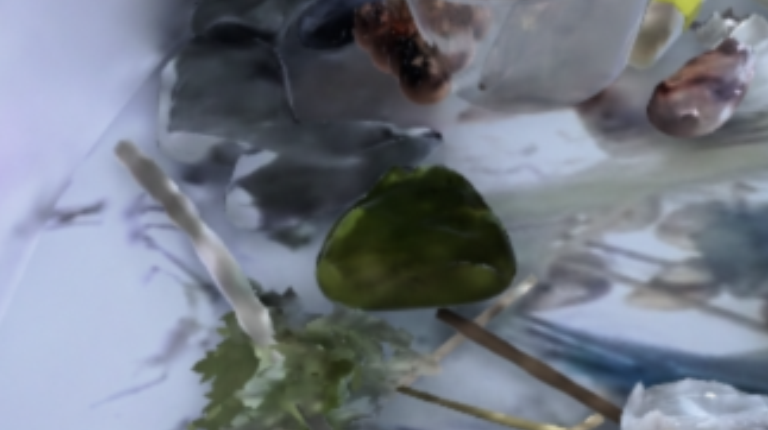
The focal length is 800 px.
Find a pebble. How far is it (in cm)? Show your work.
Position in the image: (669, 108)
Endpoints: (658, 130), (755, 52)
Apparent size = sqrt((755 - 658)^2 + (130 - 52)^2) = 124 px
True size ≈ 4.5 cm
Distance from the camera = focal length * true size / apparent size = 800 * 4.5 / 124 = 29.0 cm
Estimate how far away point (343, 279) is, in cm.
28.2
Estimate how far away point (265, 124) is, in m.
0.34
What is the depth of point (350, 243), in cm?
28.9
